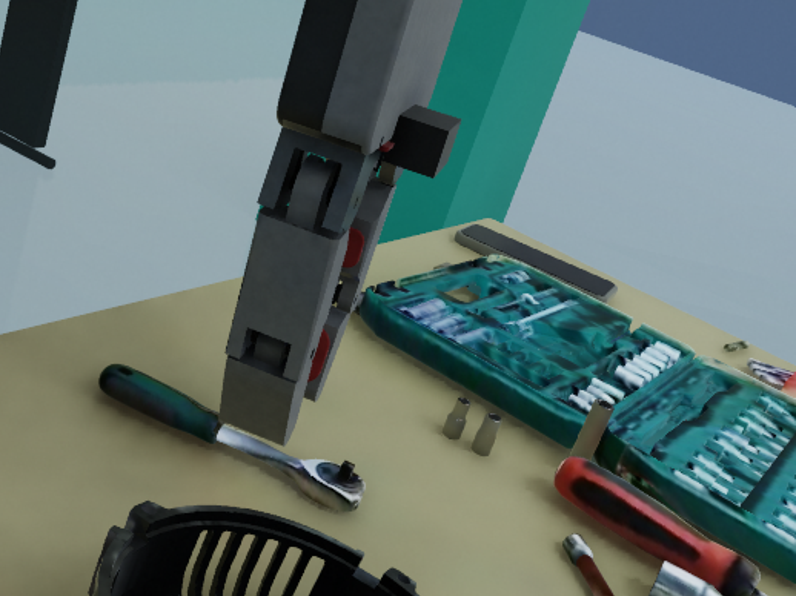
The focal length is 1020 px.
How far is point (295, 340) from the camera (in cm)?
44.6
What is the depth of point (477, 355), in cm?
69.6
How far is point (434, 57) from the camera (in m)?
0.487
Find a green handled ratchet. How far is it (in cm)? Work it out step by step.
Location: (175, 407)
Opposite edges: (98, 380), (362, 495)
Size in the image = √((362 − 98)² + (495 − 380)²) = 288 px
Actual size ≈ 15.2 cm
Depth = focal length × actual size / size in the image = 1020 × 15.2 / 288 = 53.8 cm
